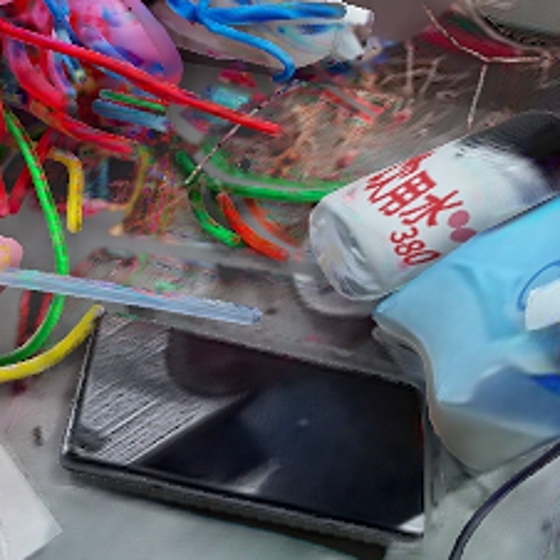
(1) What is the real-world size of the black smartphone at its longest, in inches?
Solution: 6.1
(2) Width across the black smartphone, please. Use inches.
Solution: 2.8
